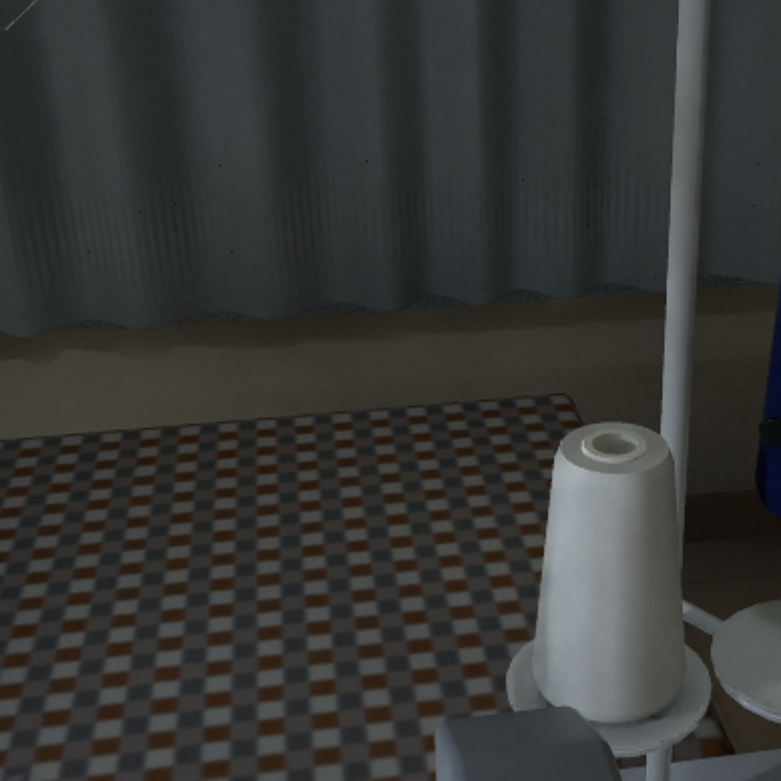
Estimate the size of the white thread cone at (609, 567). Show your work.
Physical span ≈ 11.4 cm
Edges: (609, 421), (609, 722)
Span in pixels = 722 - 421 = 301 px
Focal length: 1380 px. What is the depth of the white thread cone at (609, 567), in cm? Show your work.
Depth = focal length · physical span / span in pixels = 1380 · 11.4 / 301 = 52.3 cm
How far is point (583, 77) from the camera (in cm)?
188.0
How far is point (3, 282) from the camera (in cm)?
186.3
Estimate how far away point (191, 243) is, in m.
1.92
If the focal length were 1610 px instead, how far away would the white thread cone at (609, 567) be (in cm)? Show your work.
Depth = focal length · physical span / span in pixels = 1610 · 11.4 / 301 = 61.0 cm
